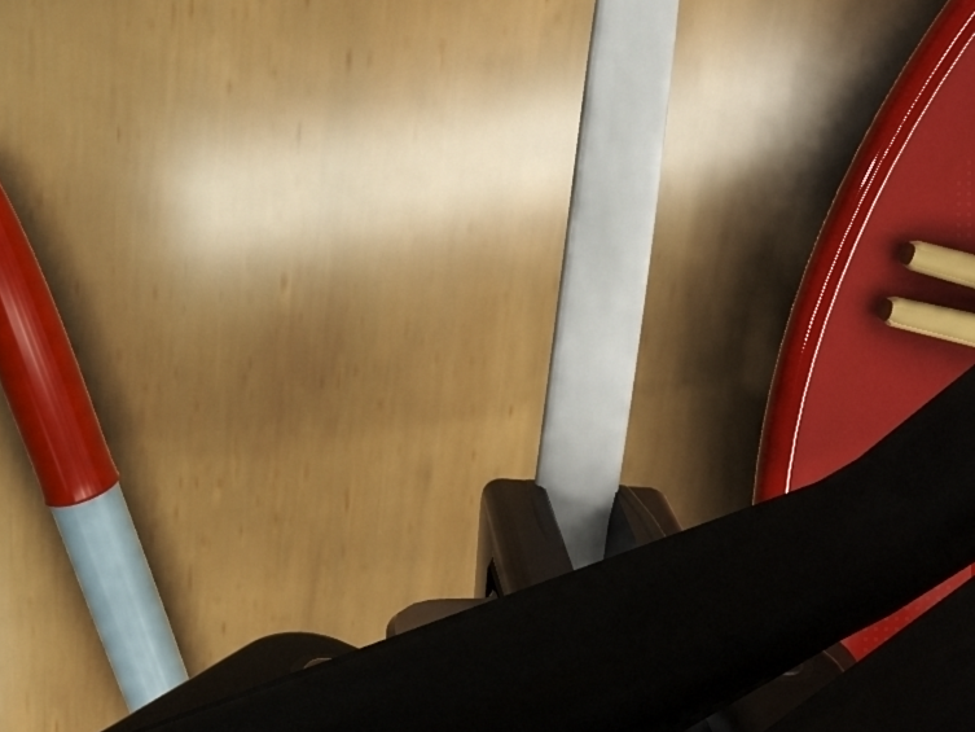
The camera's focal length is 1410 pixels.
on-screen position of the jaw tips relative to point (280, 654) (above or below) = Above
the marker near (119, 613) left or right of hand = Left
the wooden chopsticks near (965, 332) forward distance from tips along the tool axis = 1 inch
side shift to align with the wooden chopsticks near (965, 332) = Right by 2 inches
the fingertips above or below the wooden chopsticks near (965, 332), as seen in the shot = Below
